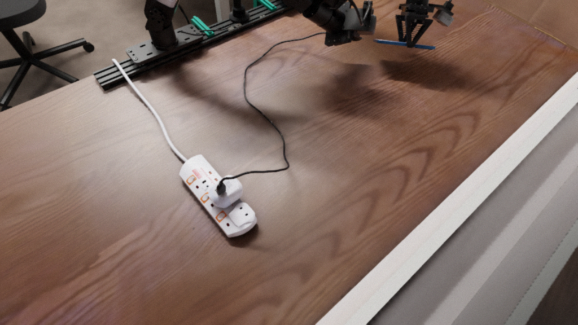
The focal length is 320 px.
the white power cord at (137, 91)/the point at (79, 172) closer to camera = the point at (79, 172)
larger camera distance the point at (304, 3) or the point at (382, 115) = the point at (382, 115)
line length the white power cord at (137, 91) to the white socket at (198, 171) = 30 centimeters
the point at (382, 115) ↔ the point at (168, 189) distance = 55 centimeters
